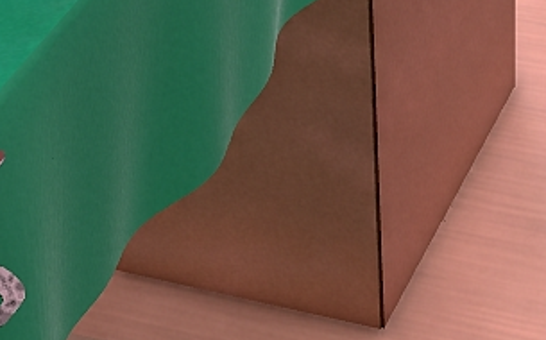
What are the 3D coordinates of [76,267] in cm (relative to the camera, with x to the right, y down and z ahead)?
(-8.1, 4.0, 97.8)

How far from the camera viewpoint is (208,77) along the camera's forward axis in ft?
3.432

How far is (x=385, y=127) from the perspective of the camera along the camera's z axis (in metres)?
1.501

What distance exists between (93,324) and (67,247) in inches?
25.31

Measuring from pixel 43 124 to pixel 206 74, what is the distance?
0.532 feet

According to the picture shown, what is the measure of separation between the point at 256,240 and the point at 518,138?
26.3cm

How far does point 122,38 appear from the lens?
952mm

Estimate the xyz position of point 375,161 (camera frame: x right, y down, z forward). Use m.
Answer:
(0.064, -0.005, 1.499)

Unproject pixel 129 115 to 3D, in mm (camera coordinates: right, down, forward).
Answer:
(-59, -23, 990)

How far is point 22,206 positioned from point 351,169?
63.5 centimetres

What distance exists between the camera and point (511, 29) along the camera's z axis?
1757 mm

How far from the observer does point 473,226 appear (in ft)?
5.455

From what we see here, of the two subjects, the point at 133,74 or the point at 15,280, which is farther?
the point at 133,74

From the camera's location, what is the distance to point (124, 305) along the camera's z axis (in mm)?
1612

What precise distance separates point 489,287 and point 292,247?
0.463ft

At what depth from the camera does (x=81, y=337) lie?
1.590 m

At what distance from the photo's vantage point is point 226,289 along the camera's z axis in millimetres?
1611

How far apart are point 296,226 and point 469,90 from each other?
197mm

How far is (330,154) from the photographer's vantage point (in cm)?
150.8
